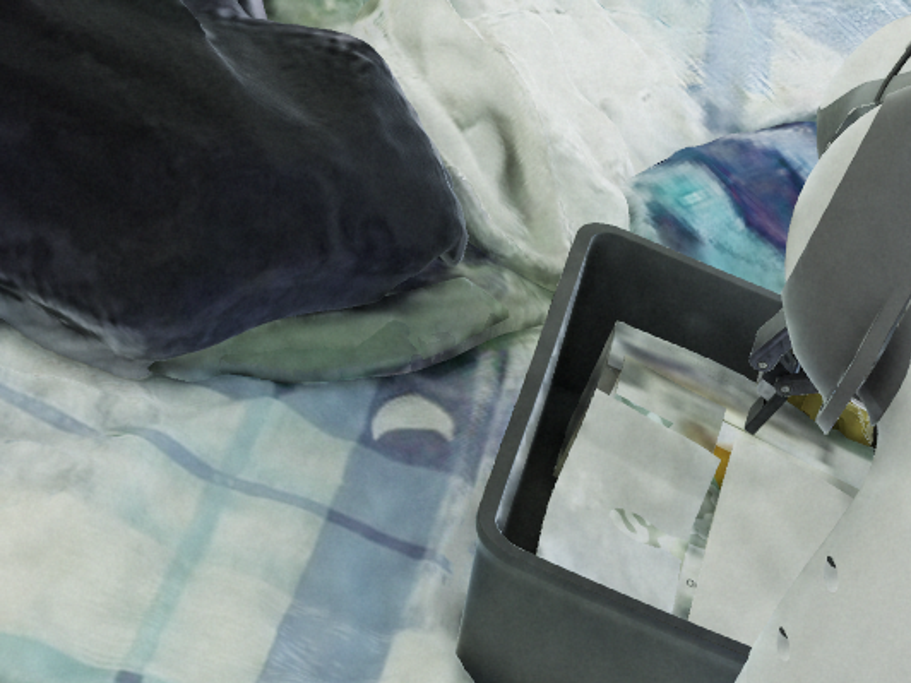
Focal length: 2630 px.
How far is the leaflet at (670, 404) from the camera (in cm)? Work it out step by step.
Real span ≈ 6.7 cm
Endpoints: (618, 376), (719, 431)
Span in pixels = √((719 - 618)² + (431 - 376)²) = 115 px
Depth = focal length · real span / span in pixels = 2630 · 6.7 / 115 = 153.2 cm
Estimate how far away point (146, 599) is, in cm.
135.6
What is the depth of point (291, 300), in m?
1.513
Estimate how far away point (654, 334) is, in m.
1.661
